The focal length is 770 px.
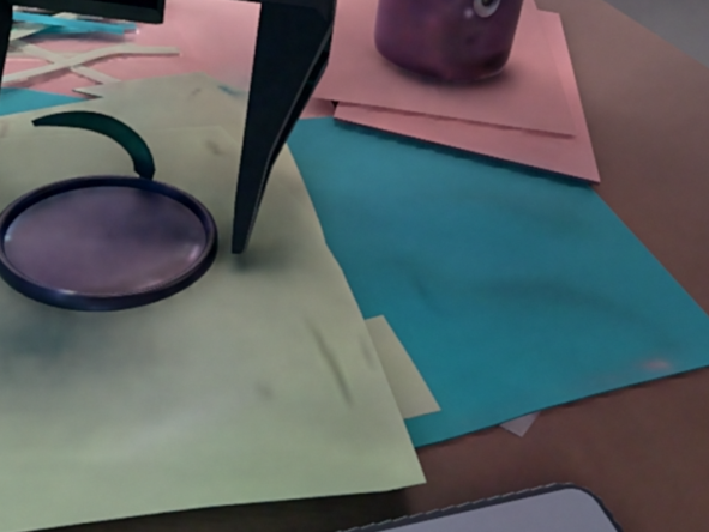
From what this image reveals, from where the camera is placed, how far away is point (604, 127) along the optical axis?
0.384m

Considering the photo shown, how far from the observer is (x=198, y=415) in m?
0.186

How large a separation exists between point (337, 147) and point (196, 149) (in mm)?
59

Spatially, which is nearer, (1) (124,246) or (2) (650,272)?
(1) (124,246)

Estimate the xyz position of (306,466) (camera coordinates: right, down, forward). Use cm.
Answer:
(-1.1, 4.6, 17.5)

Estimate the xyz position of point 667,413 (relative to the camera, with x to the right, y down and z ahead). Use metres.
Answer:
(0.092, 0.044, 0.226)

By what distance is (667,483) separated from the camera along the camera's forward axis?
0.205 metres

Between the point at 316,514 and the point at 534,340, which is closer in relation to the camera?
the point at 316,514

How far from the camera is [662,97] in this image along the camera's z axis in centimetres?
42.6

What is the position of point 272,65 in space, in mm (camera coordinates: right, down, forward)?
(-23, -56, 217)

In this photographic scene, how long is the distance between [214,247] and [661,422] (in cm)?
14.5

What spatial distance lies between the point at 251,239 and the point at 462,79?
6.82 inches

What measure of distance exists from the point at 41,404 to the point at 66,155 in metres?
0.128

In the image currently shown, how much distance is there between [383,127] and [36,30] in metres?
0.174

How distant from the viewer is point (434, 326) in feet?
0.790

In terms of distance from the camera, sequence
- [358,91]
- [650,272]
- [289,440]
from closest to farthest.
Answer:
[289,440] < [650,272] < [358,91]

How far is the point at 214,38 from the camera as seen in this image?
0.404 meters

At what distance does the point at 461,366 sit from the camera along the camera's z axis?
22.8 centimetres

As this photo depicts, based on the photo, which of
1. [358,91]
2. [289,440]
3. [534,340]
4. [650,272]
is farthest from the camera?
[358,91]

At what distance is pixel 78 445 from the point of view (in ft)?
0.571

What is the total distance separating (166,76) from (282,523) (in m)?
0.238

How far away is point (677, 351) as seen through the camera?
0.811ft

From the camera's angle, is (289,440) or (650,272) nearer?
(289,440)
